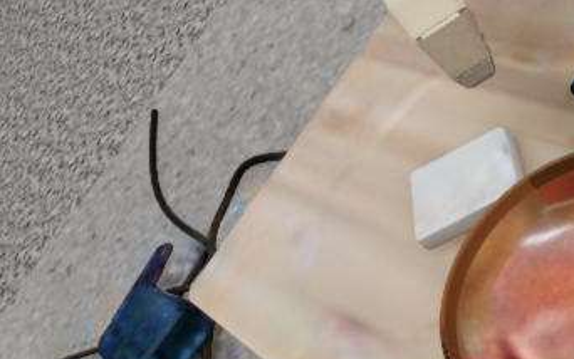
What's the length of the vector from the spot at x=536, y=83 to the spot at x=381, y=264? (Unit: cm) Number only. 19.8
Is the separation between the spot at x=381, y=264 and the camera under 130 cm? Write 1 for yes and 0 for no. 1
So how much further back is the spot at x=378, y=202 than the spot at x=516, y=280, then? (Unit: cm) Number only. 17.6
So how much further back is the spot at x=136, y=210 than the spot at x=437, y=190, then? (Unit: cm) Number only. 127.5
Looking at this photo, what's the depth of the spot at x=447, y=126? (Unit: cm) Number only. 104.8
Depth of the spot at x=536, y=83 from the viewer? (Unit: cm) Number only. 100.2
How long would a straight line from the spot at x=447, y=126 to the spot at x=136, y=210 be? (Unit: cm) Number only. 128.6
